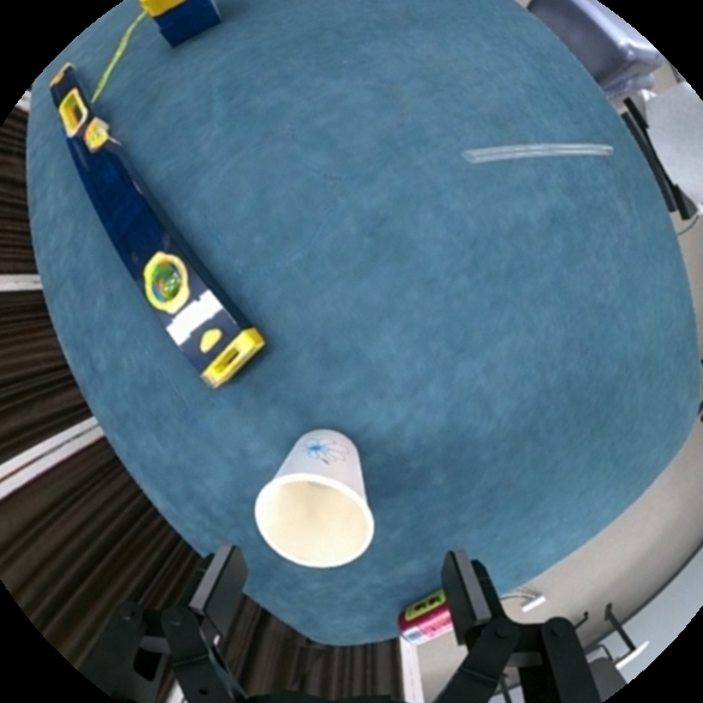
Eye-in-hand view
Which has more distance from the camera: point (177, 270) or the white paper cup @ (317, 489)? the white paper cup @ (317, 489)
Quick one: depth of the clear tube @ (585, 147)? 158 millimeters
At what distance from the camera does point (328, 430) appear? 215 millimeters
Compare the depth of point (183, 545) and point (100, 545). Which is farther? point (183, 545)
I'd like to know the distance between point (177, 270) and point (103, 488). 539 millimeters
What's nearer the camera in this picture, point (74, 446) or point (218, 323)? point (218, 323)
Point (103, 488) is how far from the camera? 390 millimeters
